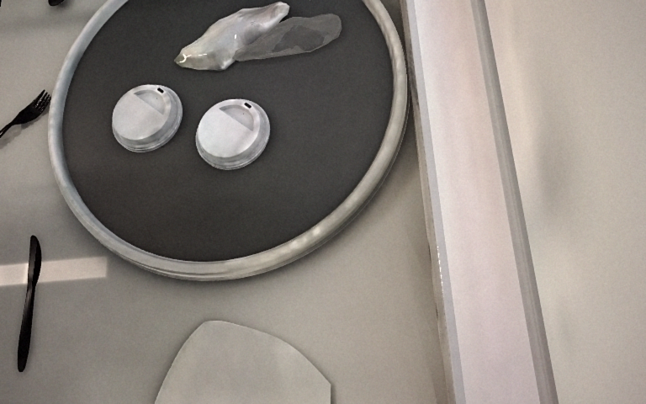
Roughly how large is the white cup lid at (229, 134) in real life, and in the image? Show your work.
True size ≈ 8.5 cm
Edge pixels: (196, 134), (268, 134)
Apparent size = 268 - 196 = 72 px
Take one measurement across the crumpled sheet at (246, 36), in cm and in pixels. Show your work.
True size ≈ 20.4 cm
Edge pixels: (181, 50), (338, 17)
Apparent size = √((338 - 181)² + (50 - 17)²) = 160 px
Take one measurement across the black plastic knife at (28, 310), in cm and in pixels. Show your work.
True size ≈ 15.6 cm
Edge pixels: (21, 371), (37, 239)
Apparent size = √((37 - 21)² + (371 - 239)²) = 133 px
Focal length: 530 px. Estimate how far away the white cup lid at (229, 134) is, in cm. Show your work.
Depth = focal length · true size / apparent size = 530 · 8.5 / 72 = 62.6 cm
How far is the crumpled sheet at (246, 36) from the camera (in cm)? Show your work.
Depth = focal length · true size / apparent size = 530 · 20.4 / 160 = 67.6 cm
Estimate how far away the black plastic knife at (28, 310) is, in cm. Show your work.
Depth = focal length · true size / apparent size = 530 · 15.6 / 133 = 62.2 cm
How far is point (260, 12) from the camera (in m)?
0.665
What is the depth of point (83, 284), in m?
0.624
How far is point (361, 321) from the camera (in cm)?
55.9
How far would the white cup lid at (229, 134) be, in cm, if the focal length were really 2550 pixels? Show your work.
Depth = focal length · true size / apparent size = 2550 · 8.5 / 72 = 301.0 cm
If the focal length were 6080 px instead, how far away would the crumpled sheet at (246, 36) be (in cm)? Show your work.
Depth = focal length · true size / apparent size = 6080 · 20.4 / 160 = 775.2 cm
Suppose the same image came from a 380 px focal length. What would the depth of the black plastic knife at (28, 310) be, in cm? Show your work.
Depth = focal length · true size / apparent size = 380 · 15.6 / 133 = 44.6 cm
